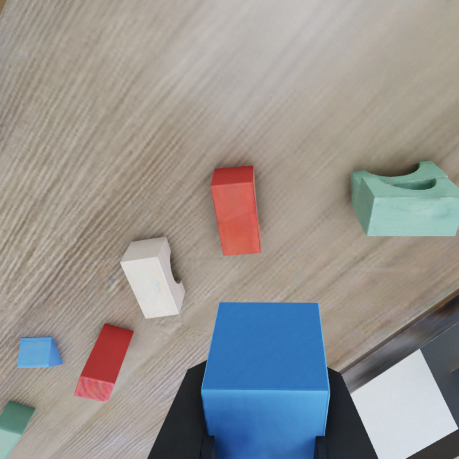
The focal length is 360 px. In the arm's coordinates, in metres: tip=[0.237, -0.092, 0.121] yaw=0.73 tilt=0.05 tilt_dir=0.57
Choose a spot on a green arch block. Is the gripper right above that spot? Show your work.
Green arch block: at (405, 219)
Where the gripper would land: (259, 167)
Error right in the image ≈ 0.092 m
Error up in the image ≈ -0.013 m
Image right, in the arm's axes = (cos(yaw), sin(yaw)) = (cos(0.73), sin(0.73)) = (0.745, 0.667)
Image up, in the arm's axes = (-sin(yaw), cos(yaw)) = (-0.667, 0.745)
Move = error right × image right + error up × image up = 0.092 × (0.745, 0.667) + (-0.013) × (-0.667, 0.745) = (0.077, 0.052) m
Target = tip + move = (0.237, -0.092) + (0.077, 0.052) = (0.314, -0.040) m
Length of the move = √(0.077² + 0.052²) = 0.093 m
Lined up (within 0.02 m)? 0.093 ≥ 0.02, so no
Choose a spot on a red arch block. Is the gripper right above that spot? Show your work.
Red arch block: at (241, 223)
Where the gripper would land: (259, 167)
Error right in the image ≈ -0.015 m
Error up in the image ≈ -0.031 m
Image right, in the arm's axes = (cos(yaw), sin(yaw)) = (cos(0.73), sin(0.73)) = (0.745, 0.667)
Image up, in the arm's axes = (-sin(yaw), cos(yaw)) = (-0.667, 0.745)
Move = error right × image right + error up × image up = -0.015 × (0.745, 0.667) + (-0.031) × (-0.667, 0.745) = (0.010, -0.033) m
Target = tip + move = (0.237, -0.092) + (0.010, -0.033) = (0.247, -0.125) m
Length of the move = √(0.010² + (-0.033)²) = 0.034 m
Lined up (within 0.02 m)? 0.034 ≥ 0.02, so no
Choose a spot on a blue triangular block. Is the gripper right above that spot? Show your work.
Blue triangular block: at (47, 347)
Where the gripper would land: (259, 167)
Error right in the image ≈ -0.210 m
Error up in the image ≈ -0.177 m
Image right, in the arm's axes = (cos(yaw), sin(yaw)) = (cos(0.73), sin(0.73)) = (0.745, 0.667)
Image up, in the arm's axes = (-sin(yaw), cos(yaw)) = (-0.667, 0.745)
Move = error right × image right + error up × image up = -0.210 × (0.745, 0.667) + (-0.177) × (-0.667, 0.745) = (-0.038, -0.272) m
Target = tip + move = (0.237, -0.092) + (-0.038, -0.272) = (0.199, -0.364) m
Length of the move = √((-0.038)² + (-0.272)²) = 0.275 m
Lined up (within 0.02 m)? 0.275 ≥ 0.02, so no
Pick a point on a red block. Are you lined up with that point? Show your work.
Red block: at (100, 380)
Where the gripper would land: (259, 167)
Error right in the image ≈ -0.138 m
Error up in the image ≈ -0.163 m
Image right, in the arm's axes = (cos(yaw), sin(yaw)) = (cos(0.73), sin(0.73)) = (0.745, 0.667)
Image up, in the arm's axes = (-sin(yaw), cos(yaw)) = (-0.667, 0.745)
Move = error right × image right + error up × image up = -0.138 × (0.745, 0.667) + (-0.163) × (-0.667, 0.745) = (0.006, -0.213) m
Target = tip + move = (0.237, -0.092) + (0.006, -0.213) = (0.243, -0.305) m
Length of the move = √(0.006² + (-0.213)²) = 0.213 m
Lined up (within 0.02 m)? 0.213 ≥ 0.02, so no
